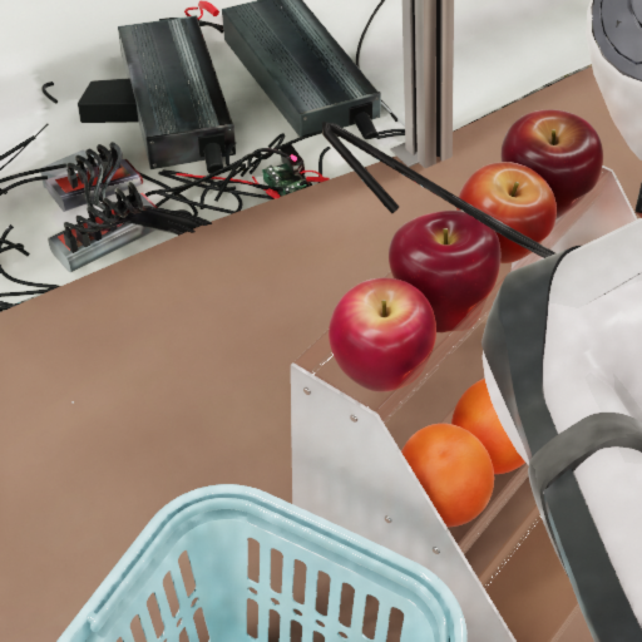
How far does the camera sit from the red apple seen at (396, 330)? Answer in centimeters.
84
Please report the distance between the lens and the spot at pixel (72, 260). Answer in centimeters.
125
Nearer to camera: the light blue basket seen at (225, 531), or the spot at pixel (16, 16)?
light blue basket seen at (225, 531)
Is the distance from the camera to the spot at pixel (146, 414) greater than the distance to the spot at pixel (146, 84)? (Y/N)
N
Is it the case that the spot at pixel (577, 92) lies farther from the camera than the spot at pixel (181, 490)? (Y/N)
Y
